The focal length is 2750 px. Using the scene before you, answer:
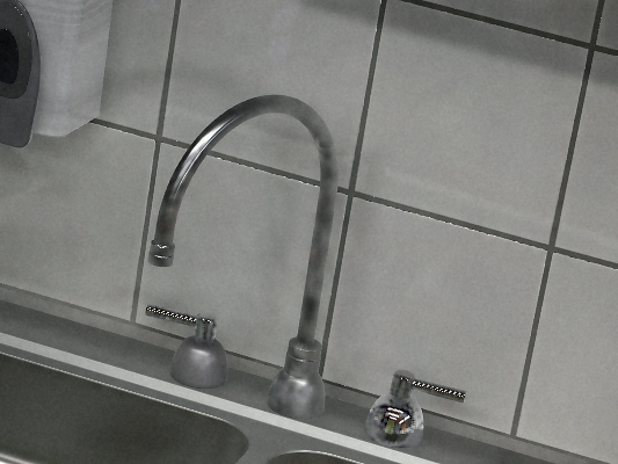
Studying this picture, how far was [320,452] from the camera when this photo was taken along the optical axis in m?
2.581

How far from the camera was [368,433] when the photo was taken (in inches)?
102.44

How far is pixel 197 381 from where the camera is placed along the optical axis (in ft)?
8.666

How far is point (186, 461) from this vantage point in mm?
2638

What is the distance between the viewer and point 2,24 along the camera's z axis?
8.511 feet

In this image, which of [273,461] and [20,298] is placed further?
[20,298]

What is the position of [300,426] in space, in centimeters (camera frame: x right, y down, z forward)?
(-0.8, 18.4, 261.0)

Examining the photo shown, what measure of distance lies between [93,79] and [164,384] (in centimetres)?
30.3

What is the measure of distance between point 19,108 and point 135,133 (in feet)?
0.463

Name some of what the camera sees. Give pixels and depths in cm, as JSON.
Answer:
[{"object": "faucet spout", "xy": [324, 227], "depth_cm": 256.9}, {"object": "grey dispenser panel", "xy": [2, 49], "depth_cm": 259.7}, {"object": "sink fixture", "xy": [209, 324], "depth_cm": 263.8}]

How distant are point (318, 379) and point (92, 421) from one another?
226mm

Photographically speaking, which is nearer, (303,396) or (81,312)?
(303,396)

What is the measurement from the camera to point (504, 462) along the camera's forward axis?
259.8 centimetres

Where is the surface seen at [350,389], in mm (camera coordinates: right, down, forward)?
(41, 155, 2707)

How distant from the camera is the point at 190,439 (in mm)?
2630

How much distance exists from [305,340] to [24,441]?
305 mm

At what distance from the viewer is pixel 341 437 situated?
2.599 m
